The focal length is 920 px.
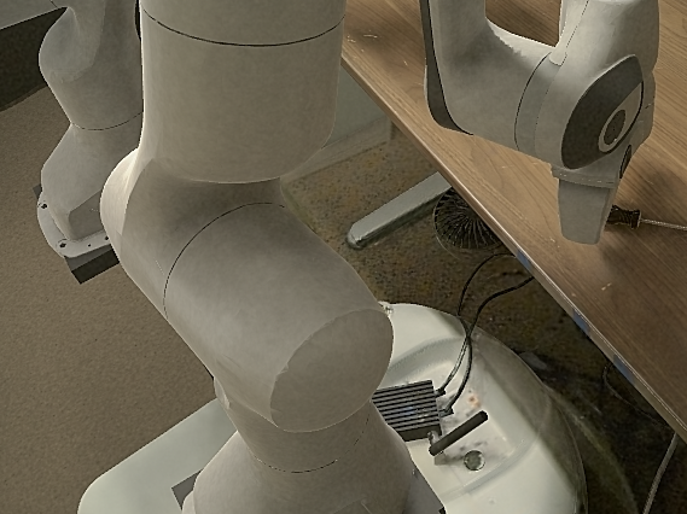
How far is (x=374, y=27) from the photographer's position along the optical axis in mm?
1308

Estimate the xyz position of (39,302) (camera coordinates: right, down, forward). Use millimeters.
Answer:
(-758, 113, 2313)

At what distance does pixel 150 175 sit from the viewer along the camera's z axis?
1.780 feet

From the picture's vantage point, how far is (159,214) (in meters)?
0.571

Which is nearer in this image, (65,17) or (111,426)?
(65,17)

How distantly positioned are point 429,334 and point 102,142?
0.724 meters

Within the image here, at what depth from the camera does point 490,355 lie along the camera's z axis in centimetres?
153.5

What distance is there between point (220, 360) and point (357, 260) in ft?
5.370

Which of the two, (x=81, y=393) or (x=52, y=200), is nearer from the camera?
(x=52, y=200)

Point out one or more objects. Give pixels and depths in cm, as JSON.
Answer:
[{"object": "black screwdriver", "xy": [634, 215], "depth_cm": 98.8}]

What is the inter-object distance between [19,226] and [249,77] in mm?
2189

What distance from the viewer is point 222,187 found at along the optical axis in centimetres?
57.7

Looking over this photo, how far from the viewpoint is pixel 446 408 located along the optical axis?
4.835ft

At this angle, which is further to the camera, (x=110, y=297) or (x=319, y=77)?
(x=110, y=297)

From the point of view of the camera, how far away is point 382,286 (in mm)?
2119

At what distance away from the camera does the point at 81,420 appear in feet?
6.796

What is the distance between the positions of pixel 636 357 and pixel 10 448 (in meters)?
1.584

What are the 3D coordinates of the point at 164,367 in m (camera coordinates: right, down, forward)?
(-0.407, 0.252, 2.111)
